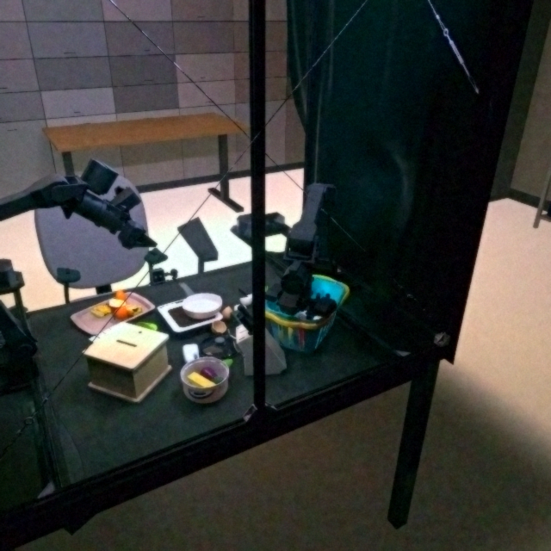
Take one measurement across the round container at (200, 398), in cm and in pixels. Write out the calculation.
True size ≈ 11.4 cm
Edge pixels: (180, 379), (228, 379)
Apparent size = 228 - 180 = 48 px
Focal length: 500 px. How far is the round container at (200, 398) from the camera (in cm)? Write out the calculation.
Depth = focal length · true size / apparent size = 500 · 11.4 / 48 = 118.8 cm
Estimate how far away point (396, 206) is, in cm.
160.5
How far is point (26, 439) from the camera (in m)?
1.10
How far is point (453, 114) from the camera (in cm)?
122.9
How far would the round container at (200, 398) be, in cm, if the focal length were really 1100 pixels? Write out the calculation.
Depth = focal length · true size / apparent size = 1100 · 11.4 / 48 = 261.2 cm
